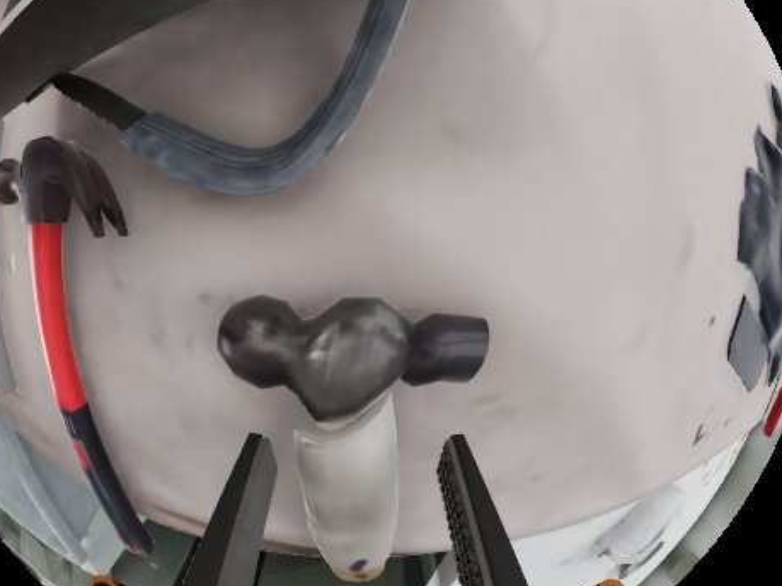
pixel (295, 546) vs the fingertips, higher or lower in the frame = lower
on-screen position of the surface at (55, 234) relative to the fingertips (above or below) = above
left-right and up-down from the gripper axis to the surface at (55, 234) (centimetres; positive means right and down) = -14.2, -7.7
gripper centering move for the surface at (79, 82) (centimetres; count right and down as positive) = -10.1, -13.6
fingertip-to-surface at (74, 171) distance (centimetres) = 15.5
